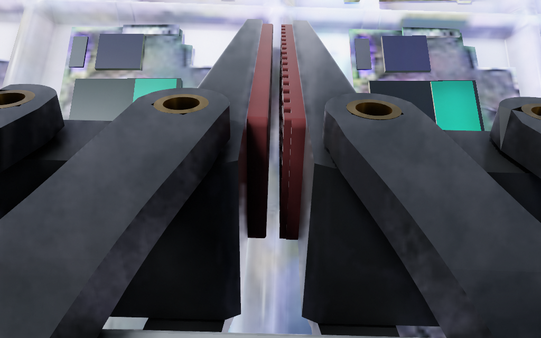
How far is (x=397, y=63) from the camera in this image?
0.130 meters

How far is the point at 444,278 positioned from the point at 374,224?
0.074 ft

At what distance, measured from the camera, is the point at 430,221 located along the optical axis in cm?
2.8

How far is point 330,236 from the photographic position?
0.158 feet

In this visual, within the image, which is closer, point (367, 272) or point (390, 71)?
point (367, 272)

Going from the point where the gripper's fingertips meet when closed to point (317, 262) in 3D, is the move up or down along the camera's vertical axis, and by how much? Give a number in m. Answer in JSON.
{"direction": "down", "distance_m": 0.042}

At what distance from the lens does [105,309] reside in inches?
0.99

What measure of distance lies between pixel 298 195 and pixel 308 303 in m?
0.016

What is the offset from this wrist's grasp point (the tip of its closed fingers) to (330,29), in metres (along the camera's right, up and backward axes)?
(0.018, 0.014, -0.015)

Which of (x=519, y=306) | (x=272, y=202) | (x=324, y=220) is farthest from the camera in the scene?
(x=272, y=202)

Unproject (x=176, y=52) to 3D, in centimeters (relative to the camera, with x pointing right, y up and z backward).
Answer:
(-3.0, 3.7, -13.3)

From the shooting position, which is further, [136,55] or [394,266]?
[136,55]

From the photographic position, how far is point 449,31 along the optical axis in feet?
0.438

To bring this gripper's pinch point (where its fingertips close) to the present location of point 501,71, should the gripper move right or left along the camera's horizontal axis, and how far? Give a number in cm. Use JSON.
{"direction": "right", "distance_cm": 7.0}

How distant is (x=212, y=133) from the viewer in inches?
1.64

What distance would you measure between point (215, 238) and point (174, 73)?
0.305 feet

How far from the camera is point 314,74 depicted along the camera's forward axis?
7.3 cm

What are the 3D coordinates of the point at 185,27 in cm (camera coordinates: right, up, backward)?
(-2.8, 4.6, -13.7)

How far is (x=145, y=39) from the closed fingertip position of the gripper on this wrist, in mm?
45

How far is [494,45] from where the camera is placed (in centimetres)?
13.5

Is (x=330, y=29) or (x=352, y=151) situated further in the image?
(x=330, y=29)

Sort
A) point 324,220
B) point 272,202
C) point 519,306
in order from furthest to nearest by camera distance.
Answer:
point 272,202, point 324,220, point 519,306

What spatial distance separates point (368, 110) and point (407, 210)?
0.021m

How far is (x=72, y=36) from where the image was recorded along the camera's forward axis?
0.135m

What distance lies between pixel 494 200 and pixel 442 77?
0.110 m

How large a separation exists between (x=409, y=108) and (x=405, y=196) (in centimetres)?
1.9

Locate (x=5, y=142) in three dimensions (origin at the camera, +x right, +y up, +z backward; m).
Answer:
(-0.026, 0.003, -0.041)
